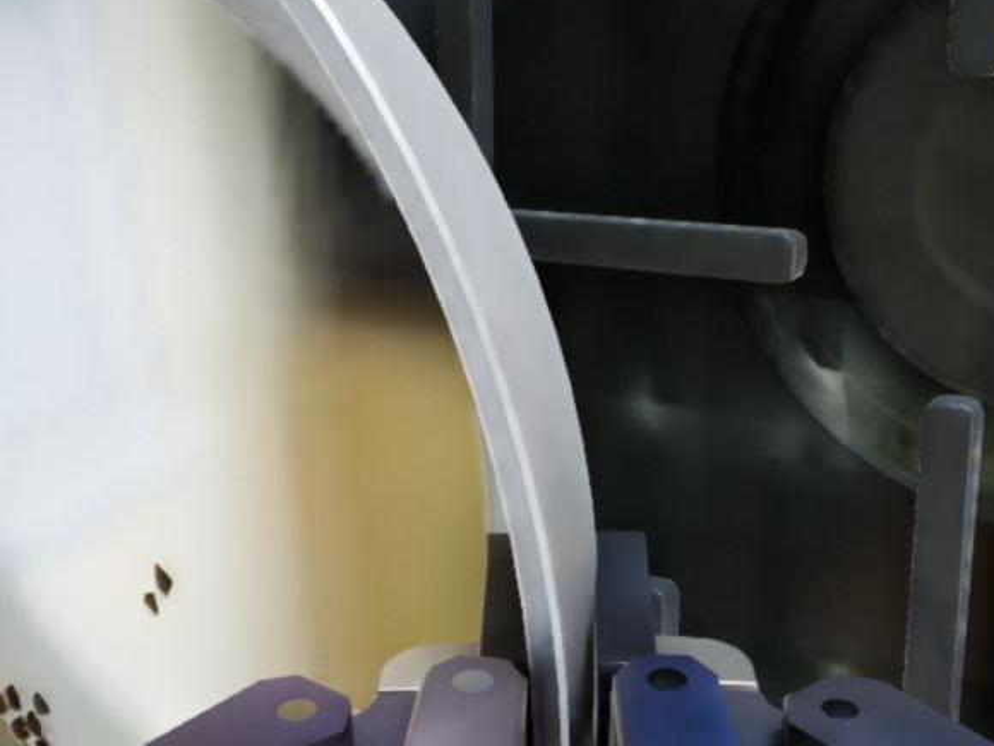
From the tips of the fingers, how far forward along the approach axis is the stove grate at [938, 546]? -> About 4 centimeters.
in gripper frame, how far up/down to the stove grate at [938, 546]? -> Go 1 centimeter down.
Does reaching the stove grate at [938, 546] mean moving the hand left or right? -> Right, that's it.
